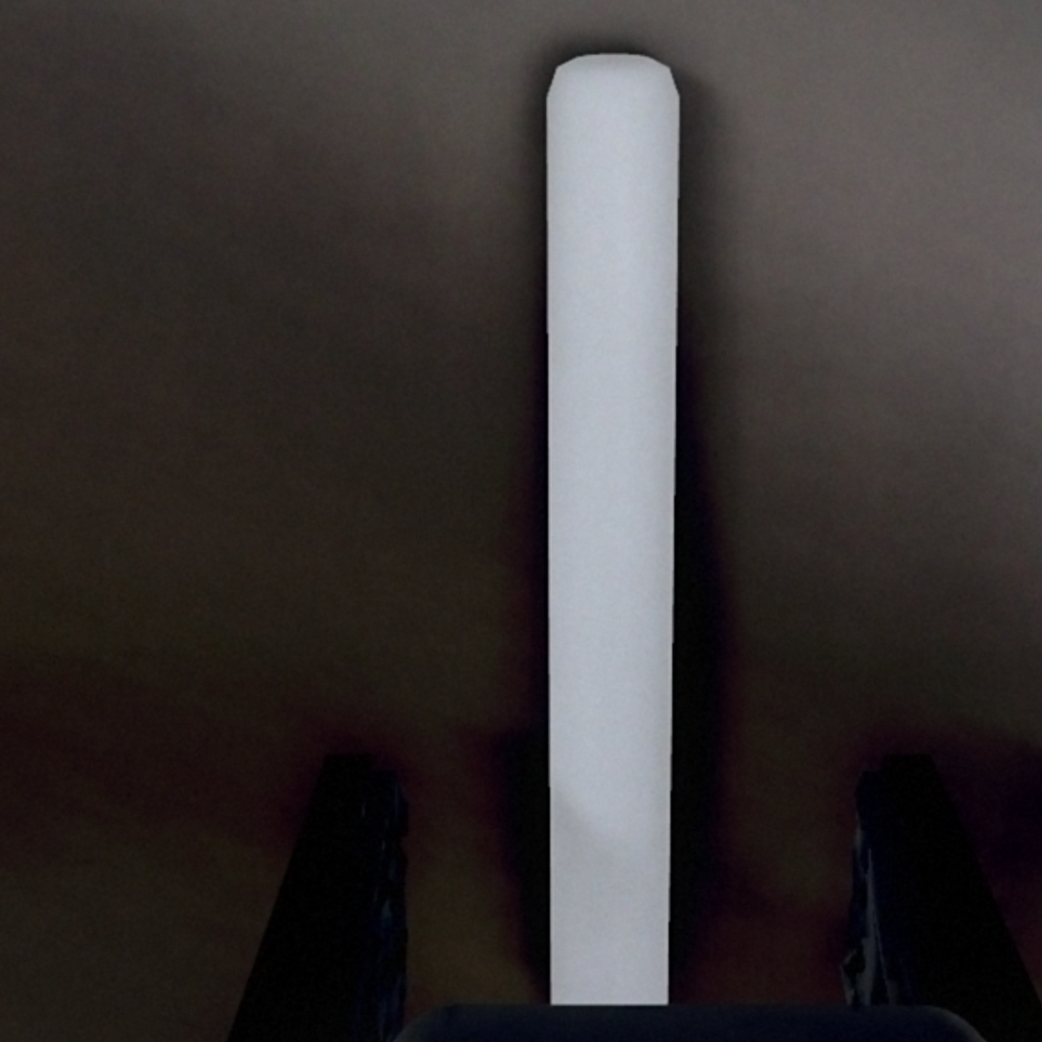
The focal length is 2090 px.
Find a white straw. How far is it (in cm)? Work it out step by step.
Pixel: (607, 192)
Edges: (548, 529), (673, 529)
Span in pixels = 673 - 548 = 125 px
Actual span ~ 1.1 cm
Distance = focal length * actual span / span in pixels = 2090 * 1.1 / 125 = 18.4 cm
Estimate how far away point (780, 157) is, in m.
0.18
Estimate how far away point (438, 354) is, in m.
0.18
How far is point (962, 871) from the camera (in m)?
0.16
